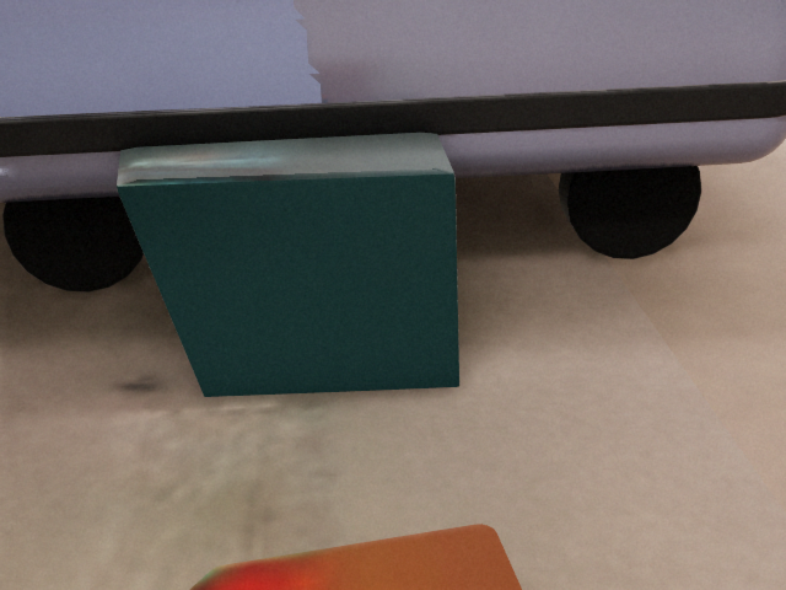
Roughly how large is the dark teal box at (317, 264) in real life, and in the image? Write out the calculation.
True size: about 21.0 cm
Edge pixels: (151, 271), (456, 259)
Apparent size = sqrt((456 - 151)^2 + (271 - 259)^2) = 305 px
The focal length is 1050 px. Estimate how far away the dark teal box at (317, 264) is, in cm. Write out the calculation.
Distance = focal length * true size / apparent size = 1050 * 21.0 / 305 = 72.3 cm
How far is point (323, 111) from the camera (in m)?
0.783
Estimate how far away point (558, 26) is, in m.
0.775
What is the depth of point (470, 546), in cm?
47.4
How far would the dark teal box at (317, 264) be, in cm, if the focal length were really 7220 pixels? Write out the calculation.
Distance = focal length * true size / apparent size = 7220 * 21.0 / 305 = 497.1 cm
